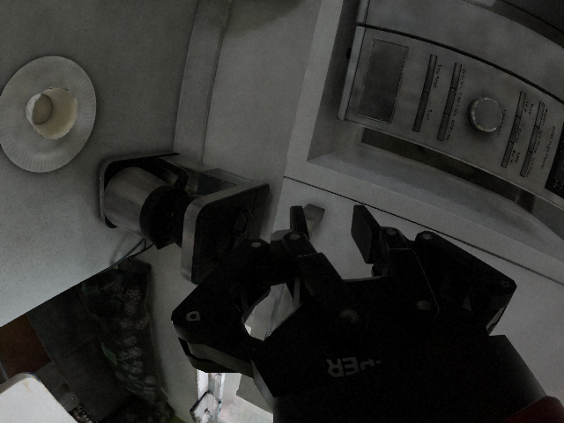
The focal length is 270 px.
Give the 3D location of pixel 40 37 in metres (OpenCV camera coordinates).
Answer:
(-0.440, -0.317, 0.270)

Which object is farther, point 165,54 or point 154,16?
point 165,54

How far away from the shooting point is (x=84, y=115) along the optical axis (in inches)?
16.98

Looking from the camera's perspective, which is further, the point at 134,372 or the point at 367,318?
the point at 134,372

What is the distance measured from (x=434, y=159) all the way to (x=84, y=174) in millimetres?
772

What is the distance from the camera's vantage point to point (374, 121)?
0.674ft

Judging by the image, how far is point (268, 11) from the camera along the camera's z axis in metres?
0.536

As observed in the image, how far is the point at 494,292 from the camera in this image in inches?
3.06

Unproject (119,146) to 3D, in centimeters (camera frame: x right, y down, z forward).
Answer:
(-40.0, -15.9, 56.4)

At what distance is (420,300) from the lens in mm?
75

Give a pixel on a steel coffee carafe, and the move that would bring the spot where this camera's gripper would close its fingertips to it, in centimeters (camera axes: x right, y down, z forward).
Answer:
(137, 202), offset (-32.5, -2.4, 32.5)

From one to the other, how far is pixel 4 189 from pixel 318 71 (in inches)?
22.62

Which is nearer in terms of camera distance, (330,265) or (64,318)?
(330,265)

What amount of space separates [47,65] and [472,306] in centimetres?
63.5

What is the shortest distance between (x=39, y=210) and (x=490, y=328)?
0.685m

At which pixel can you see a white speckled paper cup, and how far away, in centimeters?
(56, 115), 35.6 centimeters

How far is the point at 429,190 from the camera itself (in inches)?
9.71

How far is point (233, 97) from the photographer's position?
2.109 ft

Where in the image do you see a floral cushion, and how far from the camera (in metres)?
(118, 322), 0.957 metres

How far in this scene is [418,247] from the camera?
0.120m
